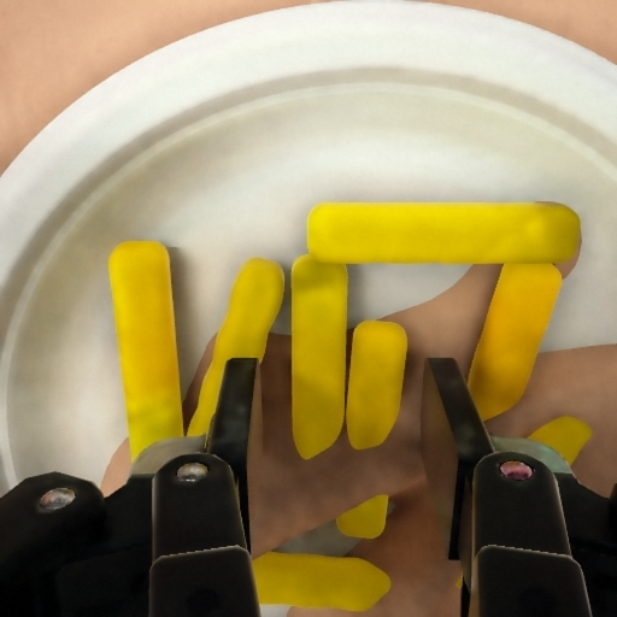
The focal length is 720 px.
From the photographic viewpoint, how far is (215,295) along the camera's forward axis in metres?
0.154

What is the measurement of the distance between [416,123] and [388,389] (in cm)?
5.4

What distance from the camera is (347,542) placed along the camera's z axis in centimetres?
18.1

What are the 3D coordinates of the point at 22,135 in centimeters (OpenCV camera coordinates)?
(-5.6, -3.4, 14.3)

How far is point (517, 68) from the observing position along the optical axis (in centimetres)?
12.3

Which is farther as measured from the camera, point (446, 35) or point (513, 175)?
point (513, 175)

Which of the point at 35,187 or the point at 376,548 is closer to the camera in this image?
the point at 35,187

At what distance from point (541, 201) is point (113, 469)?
11.3 centimetres

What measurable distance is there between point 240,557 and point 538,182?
0.315 ft

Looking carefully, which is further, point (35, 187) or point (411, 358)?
point (411, 358)

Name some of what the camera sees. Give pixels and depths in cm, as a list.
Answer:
- toy fry (512, 299): 14.5 cm

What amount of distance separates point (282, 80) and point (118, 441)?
92 millimetres

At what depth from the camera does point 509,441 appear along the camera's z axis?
123mm

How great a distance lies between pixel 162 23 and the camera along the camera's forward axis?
0.440ft

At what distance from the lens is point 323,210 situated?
13.9 centimetres

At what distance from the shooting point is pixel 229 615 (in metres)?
0.076

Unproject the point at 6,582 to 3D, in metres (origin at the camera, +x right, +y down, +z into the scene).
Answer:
(-0.037, 0.034, 0.089)

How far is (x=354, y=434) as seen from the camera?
6.16 inches
